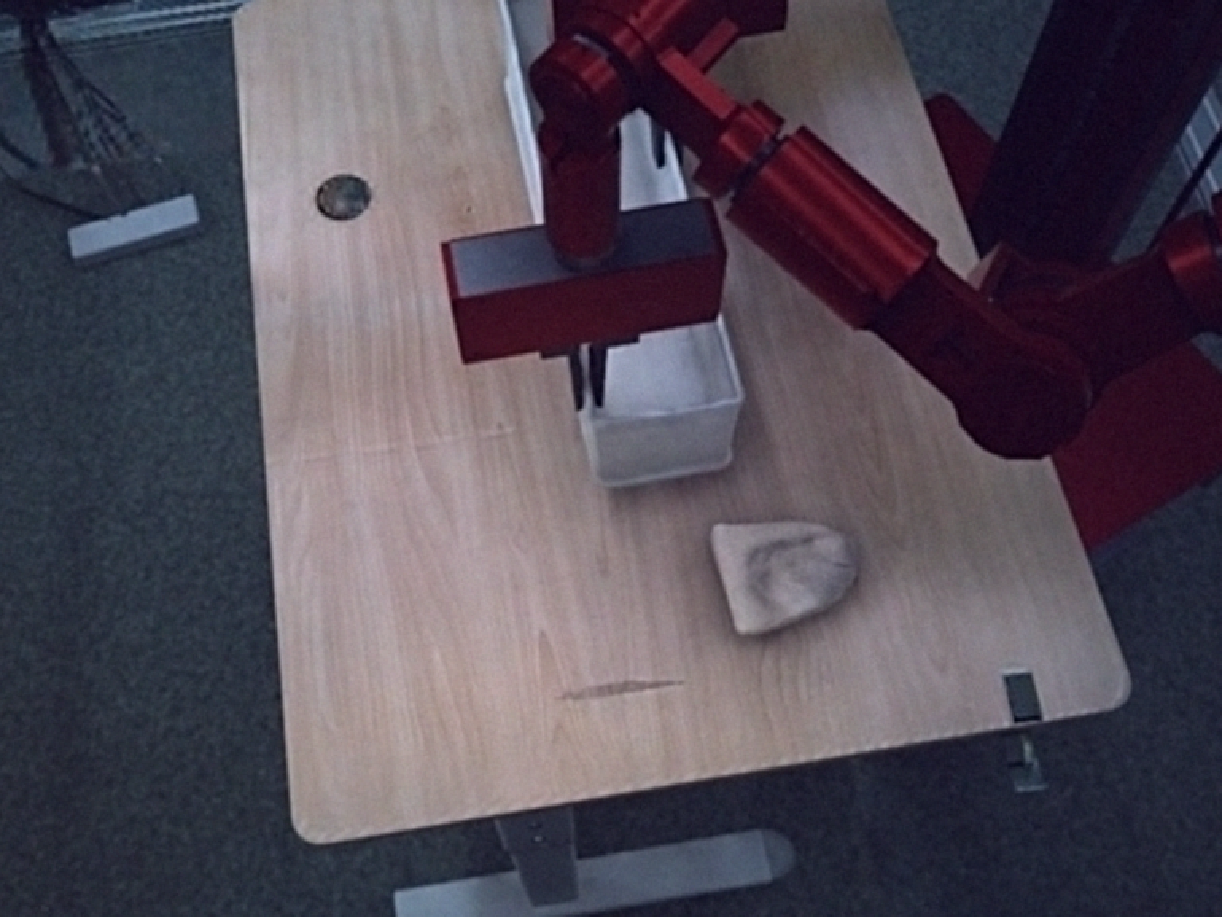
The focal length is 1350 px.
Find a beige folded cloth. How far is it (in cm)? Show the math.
Pixel: (766, 596)
Endpoints: (723, 584), (854, 545)
Size in pixels = √((854 − 723)² + (584 − 545)²) = 137 px
Real size ≈ 10.2 cm
Depth = focal length × real size / size in pixels = 1350 × 10.2 / 137 = 100.5 cm
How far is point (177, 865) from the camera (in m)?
1.574
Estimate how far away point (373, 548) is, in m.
1.033
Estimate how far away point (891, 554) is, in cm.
100.7
